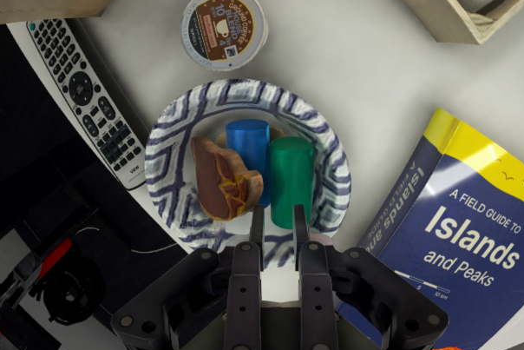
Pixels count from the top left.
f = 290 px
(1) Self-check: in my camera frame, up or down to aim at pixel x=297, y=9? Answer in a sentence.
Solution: To face pixel x=297, y=9 head-on, the arm should shift in its camera frame up.
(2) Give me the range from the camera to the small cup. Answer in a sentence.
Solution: The distance from the camera to the small cup is 13.7 centimetres.
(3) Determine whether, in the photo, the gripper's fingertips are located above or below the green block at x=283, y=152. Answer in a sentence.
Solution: In the photo, the gripper's fingertips are below the green block at x=283, y=152.
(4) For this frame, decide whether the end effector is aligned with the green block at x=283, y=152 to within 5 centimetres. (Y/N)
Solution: Y
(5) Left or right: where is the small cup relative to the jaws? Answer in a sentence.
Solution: The small cup lies to the gripper's left.
